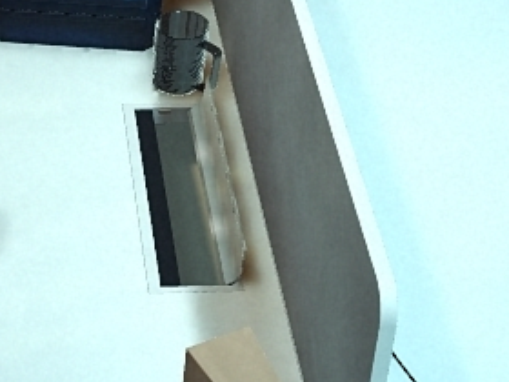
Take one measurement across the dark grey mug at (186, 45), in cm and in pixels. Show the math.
Actual size ≈ 11.4 cm
Endpoints: (186, 10), (186, 94)
Size in pixels = 94 − 10 = 84 px
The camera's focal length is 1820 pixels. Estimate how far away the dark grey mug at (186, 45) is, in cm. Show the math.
Depth = focal length × actual size ÷ size in pixels = 1820 × 11.4 ÷ 84 = 247.0 cm
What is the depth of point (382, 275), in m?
1.68
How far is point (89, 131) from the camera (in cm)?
239.8
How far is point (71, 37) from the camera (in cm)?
254.5
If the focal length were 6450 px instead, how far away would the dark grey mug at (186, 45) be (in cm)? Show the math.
Depth = focal length × actual size ÷ size in pixels = 6450 × 11.4 ÷ 84 = 875.4 cm
